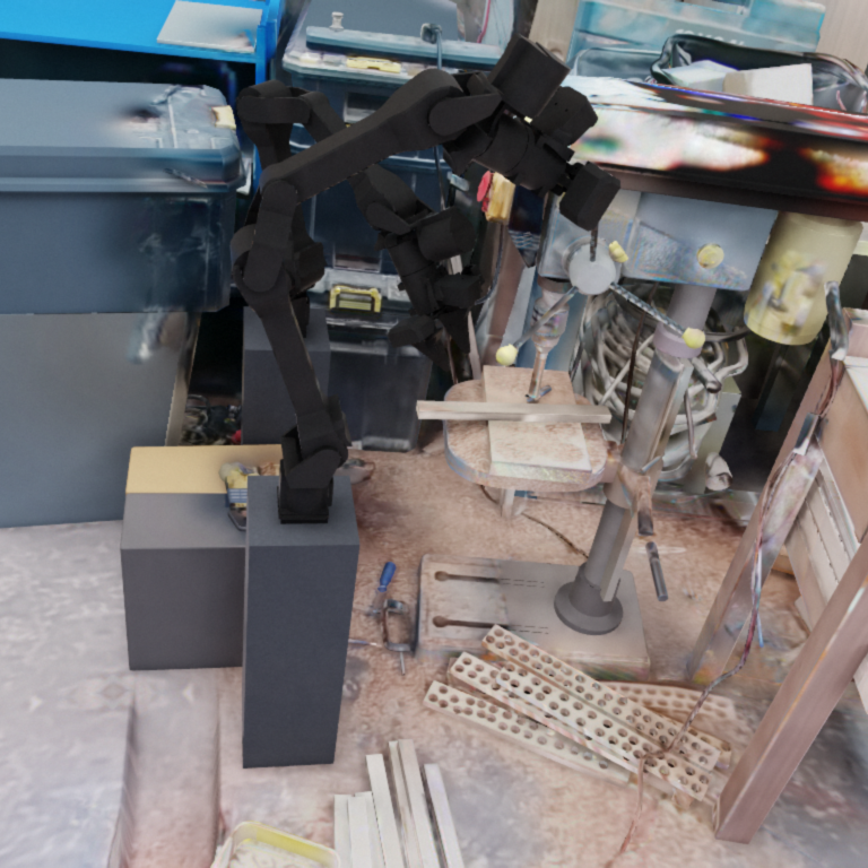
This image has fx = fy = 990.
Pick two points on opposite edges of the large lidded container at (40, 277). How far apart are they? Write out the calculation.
Actual size ≈ 79.6 cm
Edge pixels: (33, 525), (47, 80)
Apparent size = √((47 - 33)² + (525 - 80)²) = 445 px
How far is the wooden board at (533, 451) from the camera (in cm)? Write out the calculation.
Actual size ≈ 15.2 cm
Edge pixels: (488, 451), (587, 453)
Apparent size = √((587 - 488)² + (453 - 451)²) = 99 px
Distance from the camera = focal length × actual size / apparent size = 990 × 15.2 / 99 = 152.0 cm
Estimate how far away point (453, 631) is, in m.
1.718
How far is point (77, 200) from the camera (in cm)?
151.4
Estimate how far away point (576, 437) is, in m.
1.506
